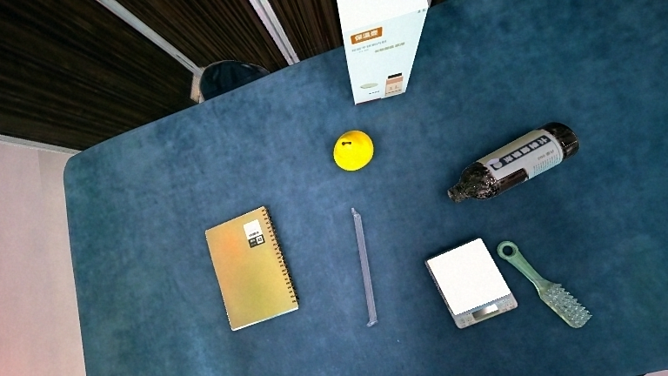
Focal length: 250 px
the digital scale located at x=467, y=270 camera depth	0.423 meters
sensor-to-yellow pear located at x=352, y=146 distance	0.418 meters
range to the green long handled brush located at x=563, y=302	0.395 meters
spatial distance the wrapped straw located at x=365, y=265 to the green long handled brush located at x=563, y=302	0.316 meters
